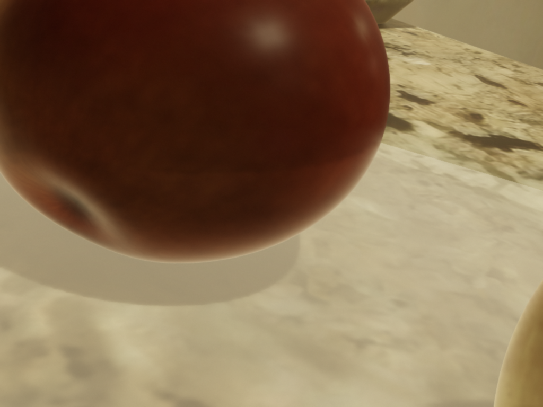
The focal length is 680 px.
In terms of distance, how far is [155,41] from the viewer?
0.290 ft

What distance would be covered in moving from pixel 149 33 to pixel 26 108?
21 millimetres

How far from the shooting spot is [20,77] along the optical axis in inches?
3.71

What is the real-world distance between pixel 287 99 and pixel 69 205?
1.54 inches

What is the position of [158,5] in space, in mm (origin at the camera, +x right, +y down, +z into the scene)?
(-15, -26, 90)

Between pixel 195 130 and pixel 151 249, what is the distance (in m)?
0.023

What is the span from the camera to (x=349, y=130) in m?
0.097

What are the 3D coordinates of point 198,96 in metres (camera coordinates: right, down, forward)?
(-0.009, -0.014, 0.088)

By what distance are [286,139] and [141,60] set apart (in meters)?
0.021

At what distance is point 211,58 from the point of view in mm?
88

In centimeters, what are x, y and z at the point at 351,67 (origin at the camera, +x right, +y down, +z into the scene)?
(1.1, -1.9, 9.6)

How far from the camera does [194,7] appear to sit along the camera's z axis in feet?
0.294

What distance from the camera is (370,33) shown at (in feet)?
0.338

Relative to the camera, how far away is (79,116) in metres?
0.090

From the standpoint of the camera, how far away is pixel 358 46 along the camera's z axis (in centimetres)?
9.8

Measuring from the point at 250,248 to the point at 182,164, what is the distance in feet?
0.069

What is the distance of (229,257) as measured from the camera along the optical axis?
0.108m
